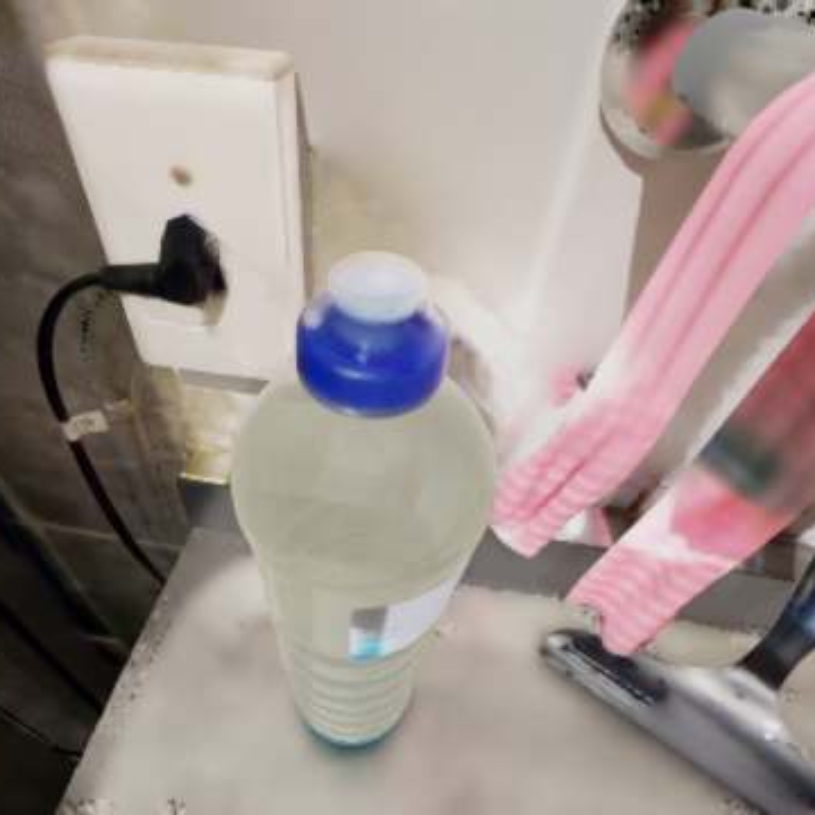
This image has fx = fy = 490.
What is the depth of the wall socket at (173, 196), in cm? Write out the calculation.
Physical size ≈ 11.7 cm
Opposite edges: (167, 43), (181, 368)
Size in the image = sqrt((181 - 167)^2 + (368 - 43)^2) = 325 px
Depth = focal length * physical size / size in the image = 490 * 11.7 / 325 = 17.6 cm
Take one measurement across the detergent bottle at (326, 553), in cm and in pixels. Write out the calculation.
Physical size ≈ 4.8 cm
Opposite edges: (251, 547), (466, 566)
Size in the image = sqrt((466 - 251)^2 + (566 - 547)^2) = 216 px
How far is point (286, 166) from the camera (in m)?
0.158
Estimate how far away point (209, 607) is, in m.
0.258
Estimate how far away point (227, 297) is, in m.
0.190
